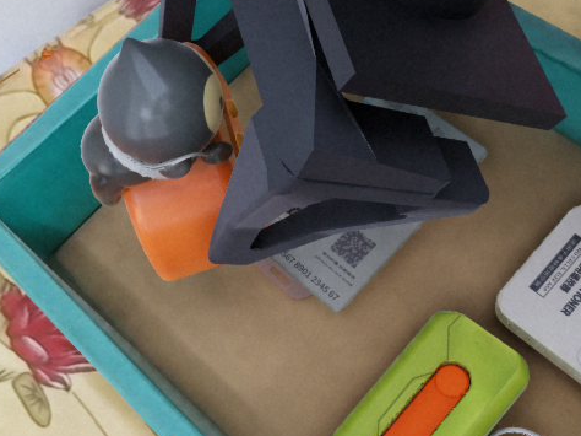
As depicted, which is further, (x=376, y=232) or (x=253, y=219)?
(x=376, y=232)

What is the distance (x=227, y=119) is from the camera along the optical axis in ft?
0.854

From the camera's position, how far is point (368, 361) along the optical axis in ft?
0.997

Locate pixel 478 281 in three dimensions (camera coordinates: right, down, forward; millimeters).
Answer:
(70, 24, 309)

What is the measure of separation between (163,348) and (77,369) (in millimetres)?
37

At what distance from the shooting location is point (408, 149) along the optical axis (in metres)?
0.193

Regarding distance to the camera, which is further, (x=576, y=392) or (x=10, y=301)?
(x=10, y=301)

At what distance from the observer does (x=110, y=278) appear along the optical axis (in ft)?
1.105

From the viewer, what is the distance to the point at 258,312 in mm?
319

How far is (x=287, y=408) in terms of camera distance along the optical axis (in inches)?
11.89

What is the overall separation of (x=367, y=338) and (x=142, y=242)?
0.107 meters

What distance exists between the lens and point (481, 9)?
0.637 ft

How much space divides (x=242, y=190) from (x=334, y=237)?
12.8 centimetres

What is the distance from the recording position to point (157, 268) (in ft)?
0.810

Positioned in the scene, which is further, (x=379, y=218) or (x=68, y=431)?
(x=68, y=431)

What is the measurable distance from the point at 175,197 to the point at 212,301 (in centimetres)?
10.3

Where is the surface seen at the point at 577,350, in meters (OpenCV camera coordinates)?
(0.095, 0.044, 0.277)
